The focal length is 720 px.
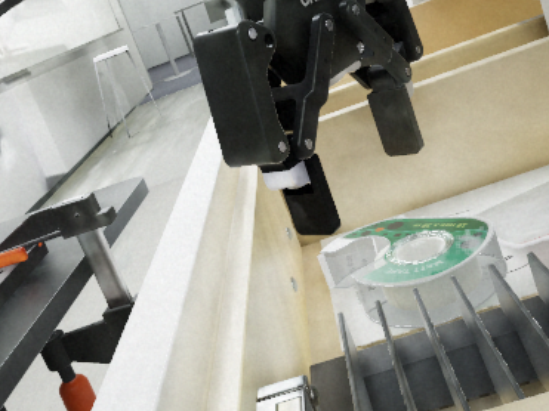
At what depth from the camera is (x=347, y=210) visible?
49.2cm

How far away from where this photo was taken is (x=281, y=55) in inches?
12.32

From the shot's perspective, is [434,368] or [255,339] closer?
[255,339]

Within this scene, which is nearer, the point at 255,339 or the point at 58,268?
the point at 255,339

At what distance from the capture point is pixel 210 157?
388mm

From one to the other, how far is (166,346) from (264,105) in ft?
0.400

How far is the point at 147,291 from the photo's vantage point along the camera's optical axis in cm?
24.0

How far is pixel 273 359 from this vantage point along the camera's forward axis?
0.267 m

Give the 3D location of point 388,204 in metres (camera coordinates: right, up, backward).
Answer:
(0.076, 0.001, -0.491)

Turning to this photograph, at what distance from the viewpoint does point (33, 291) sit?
491 mm

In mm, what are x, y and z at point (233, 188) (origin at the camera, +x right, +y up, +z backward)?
(-22, 9, -381)

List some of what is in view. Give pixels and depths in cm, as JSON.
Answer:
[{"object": "black slotted rack", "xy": [481, 364], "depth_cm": 30.2}]

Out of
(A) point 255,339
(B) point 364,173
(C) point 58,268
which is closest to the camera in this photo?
(A) point 255,339

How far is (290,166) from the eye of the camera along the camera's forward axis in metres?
0.309

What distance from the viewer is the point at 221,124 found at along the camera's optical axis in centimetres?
30.1

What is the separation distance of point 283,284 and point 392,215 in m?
0.159

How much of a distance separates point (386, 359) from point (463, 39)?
0.627 m

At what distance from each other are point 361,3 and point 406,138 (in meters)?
0.079
